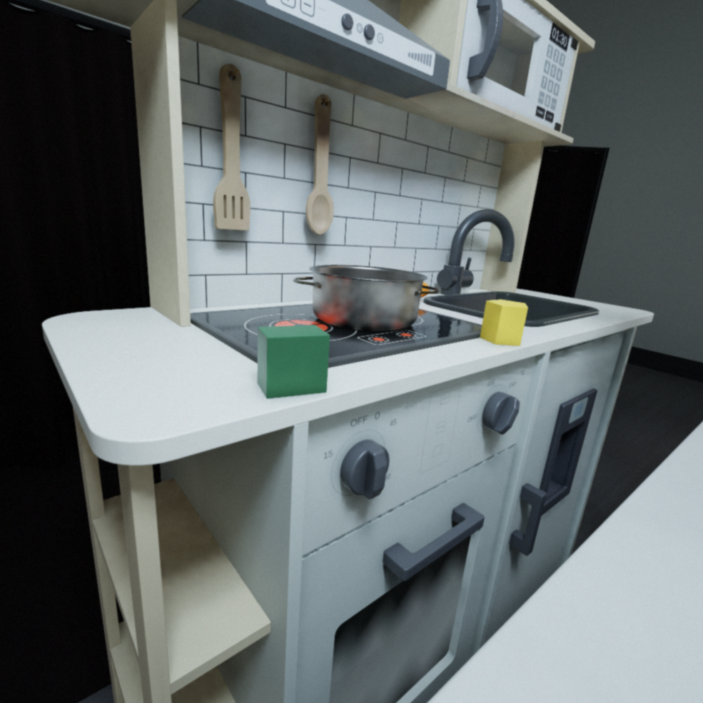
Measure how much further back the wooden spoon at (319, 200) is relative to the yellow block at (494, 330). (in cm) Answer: approximately 9.5 cm
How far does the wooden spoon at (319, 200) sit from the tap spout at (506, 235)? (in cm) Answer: approximately 36.5 cm
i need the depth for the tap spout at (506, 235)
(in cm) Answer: approximately 70.5 cm
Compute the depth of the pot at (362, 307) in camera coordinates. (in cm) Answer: approximately 38.4 cm
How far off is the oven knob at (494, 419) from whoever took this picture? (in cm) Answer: approximately 40.0 cm
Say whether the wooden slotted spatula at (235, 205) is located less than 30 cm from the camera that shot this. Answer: no
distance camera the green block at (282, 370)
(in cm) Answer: approximately 24.2 cm
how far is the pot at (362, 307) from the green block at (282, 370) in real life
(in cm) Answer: approximately 15.9 cm
